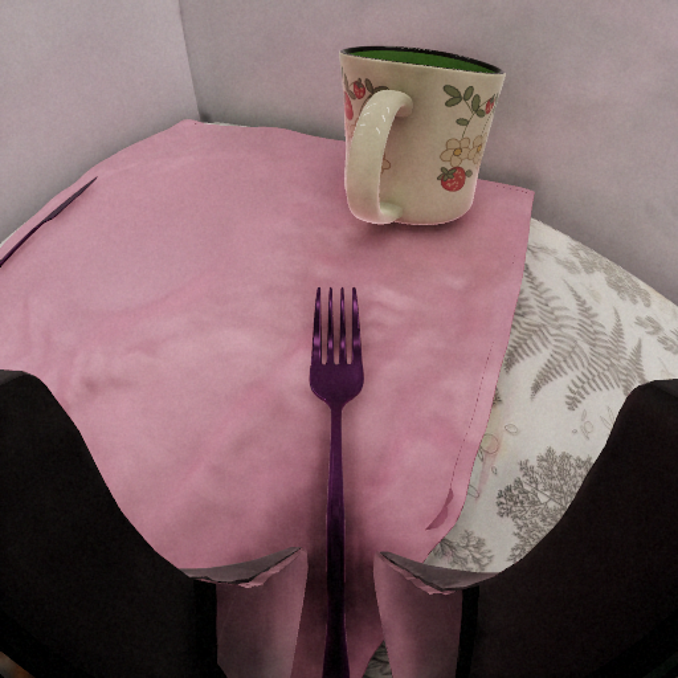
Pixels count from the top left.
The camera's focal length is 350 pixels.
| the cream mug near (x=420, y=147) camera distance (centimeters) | 17 |
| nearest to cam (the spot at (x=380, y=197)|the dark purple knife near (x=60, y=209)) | spot at (x=380, y=197) |
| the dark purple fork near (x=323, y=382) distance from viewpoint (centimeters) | 15 |
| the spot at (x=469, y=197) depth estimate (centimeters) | 21 |
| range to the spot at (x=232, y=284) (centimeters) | 19 |
